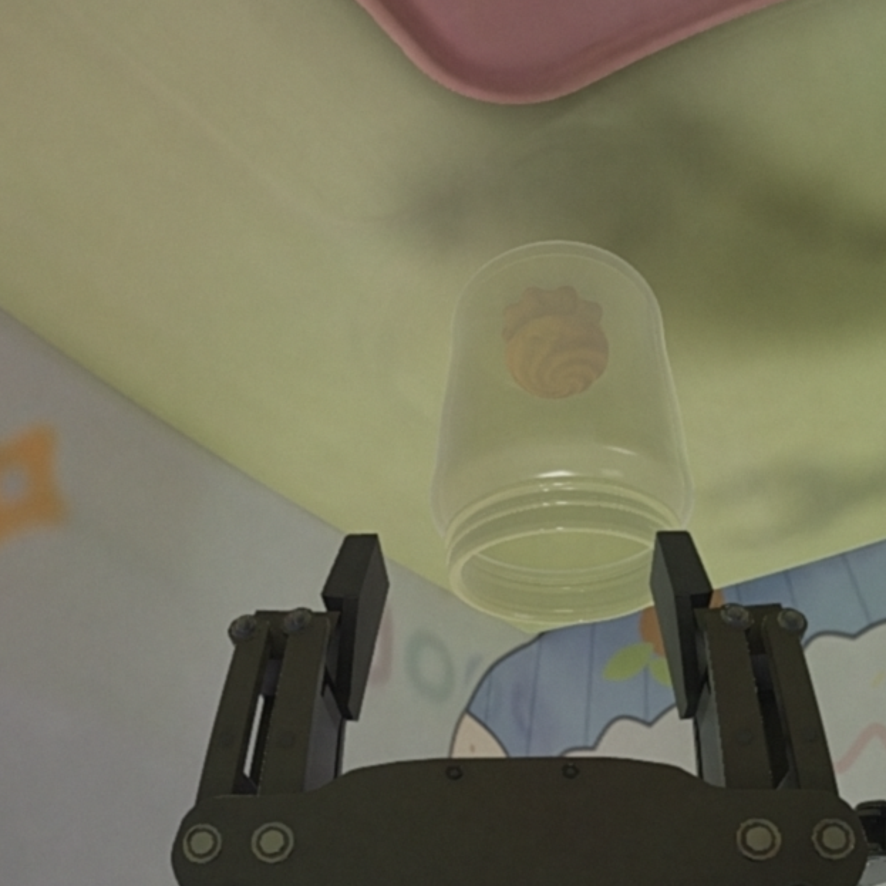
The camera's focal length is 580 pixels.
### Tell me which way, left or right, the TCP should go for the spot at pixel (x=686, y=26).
right

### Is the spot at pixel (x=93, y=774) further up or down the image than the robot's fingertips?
down

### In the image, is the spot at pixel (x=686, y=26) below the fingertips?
no

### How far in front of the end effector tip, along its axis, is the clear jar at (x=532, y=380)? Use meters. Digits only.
0.060

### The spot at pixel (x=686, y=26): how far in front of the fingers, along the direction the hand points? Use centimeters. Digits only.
8.7

